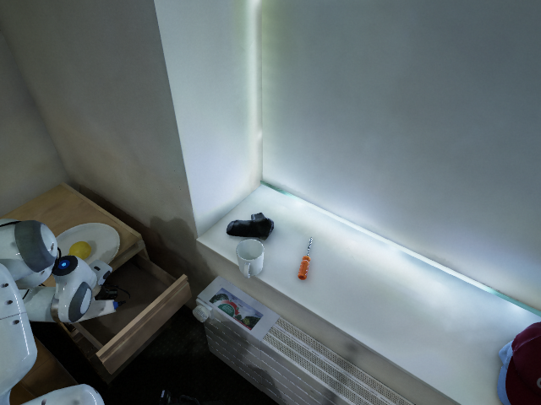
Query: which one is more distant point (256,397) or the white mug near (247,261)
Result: point (256,397)
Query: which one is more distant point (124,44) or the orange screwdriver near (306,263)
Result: the orange screwdriver near (306,263)
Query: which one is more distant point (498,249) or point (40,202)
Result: point (40,202)
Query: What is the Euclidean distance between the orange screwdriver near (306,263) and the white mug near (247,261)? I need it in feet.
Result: approx. 0.7 feet
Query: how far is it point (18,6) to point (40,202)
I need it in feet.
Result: approx. 2.5 feet
